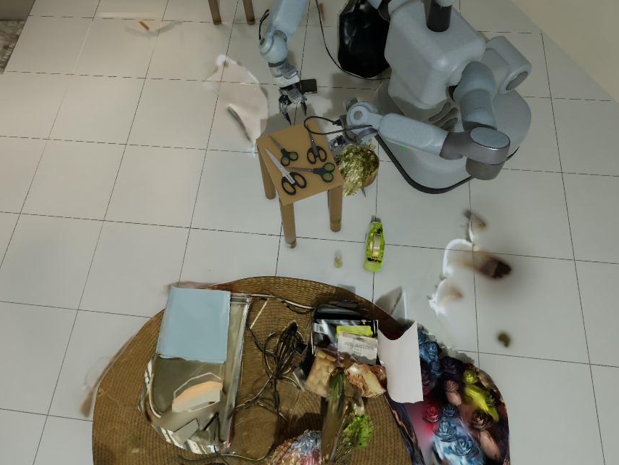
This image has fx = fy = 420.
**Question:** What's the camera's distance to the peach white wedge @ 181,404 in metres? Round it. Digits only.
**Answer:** 1.6

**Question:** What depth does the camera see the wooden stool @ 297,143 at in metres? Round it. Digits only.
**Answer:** 1.6

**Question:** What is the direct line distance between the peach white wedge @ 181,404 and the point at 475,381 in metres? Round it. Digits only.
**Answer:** 1.1

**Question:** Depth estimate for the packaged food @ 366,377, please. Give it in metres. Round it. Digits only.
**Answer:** 1.5

